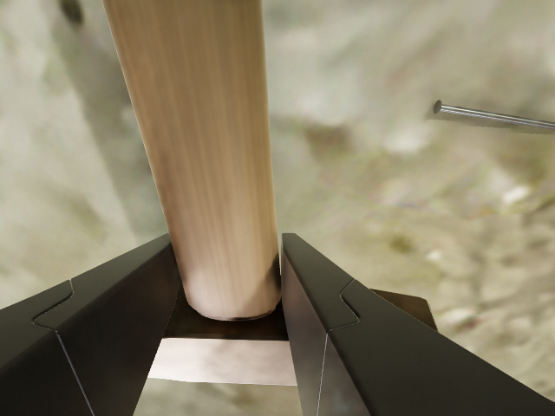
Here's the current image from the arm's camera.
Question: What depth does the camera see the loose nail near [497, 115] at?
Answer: ~11.4 centimetres.

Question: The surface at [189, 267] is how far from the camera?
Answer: ~9.0 centimetres.

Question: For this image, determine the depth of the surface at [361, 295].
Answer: ~6.2 centimetres.

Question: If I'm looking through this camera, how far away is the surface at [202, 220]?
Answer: ~8.0 centimetres.

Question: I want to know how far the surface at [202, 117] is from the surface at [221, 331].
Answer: ~6.0 centimetres.

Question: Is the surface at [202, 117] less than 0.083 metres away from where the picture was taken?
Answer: Yes.

